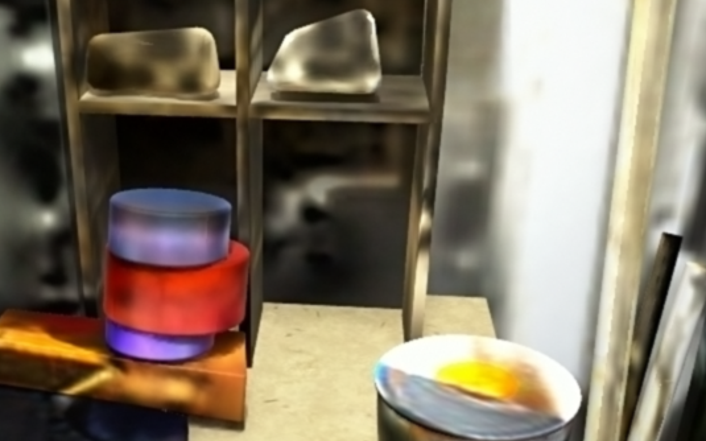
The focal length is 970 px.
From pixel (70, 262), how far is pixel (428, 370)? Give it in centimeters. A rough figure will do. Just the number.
33
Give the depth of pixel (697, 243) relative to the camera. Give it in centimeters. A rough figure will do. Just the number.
91
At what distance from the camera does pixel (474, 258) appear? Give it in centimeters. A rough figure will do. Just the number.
92
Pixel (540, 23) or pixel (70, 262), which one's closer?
pixel (70, 262)
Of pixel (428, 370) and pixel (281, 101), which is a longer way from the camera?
pixel (281, 101)
